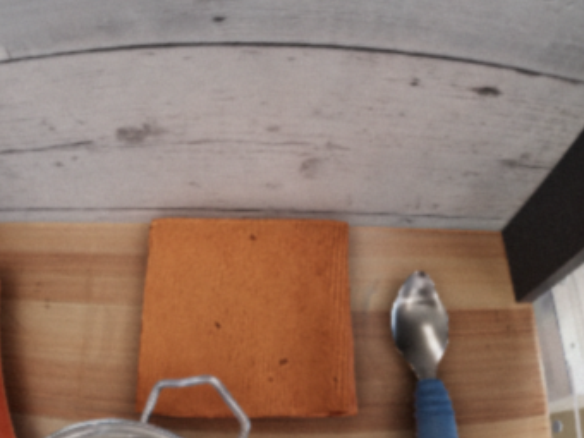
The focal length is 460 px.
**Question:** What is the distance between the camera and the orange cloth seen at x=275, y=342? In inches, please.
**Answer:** 8.1 inches

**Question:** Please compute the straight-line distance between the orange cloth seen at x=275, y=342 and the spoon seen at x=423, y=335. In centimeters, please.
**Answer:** 7.4 centimeters

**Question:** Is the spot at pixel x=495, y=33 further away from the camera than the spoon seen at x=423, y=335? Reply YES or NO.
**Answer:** NO

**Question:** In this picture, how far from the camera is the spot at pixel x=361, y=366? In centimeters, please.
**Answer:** 21.1 centimeters

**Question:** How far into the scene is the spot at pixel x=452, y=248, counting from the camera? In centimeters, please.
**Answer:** 24.7 centimeters

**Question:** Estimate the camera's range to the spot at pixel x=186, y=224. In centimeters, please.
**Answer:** 22.8 centimeters

